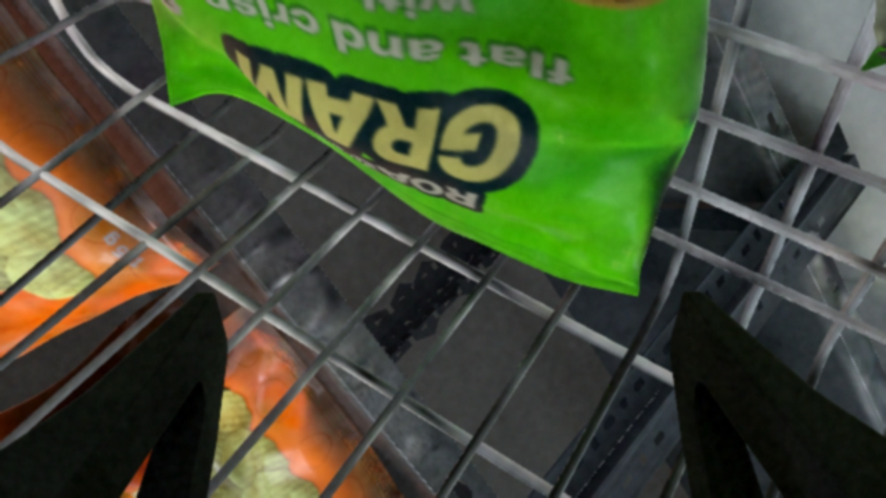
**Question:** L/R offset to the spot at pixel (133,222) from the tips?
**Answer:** left: 16 cm

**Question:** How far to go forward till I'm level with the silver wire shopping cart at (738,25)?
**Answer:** 6 cm

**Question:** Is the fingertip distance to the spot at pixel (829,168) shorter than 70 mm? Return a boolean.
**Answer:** false

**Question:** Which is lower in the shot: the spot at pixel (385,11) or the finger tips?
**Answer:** the finger tips

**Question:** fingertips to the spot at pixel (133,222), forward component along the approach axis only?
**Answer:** 23 cm

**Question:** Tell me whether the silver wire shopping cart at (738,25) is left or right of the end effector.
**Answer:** right

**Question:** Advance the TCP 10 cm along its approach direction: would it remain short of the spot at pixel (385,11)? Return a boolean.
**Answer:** false

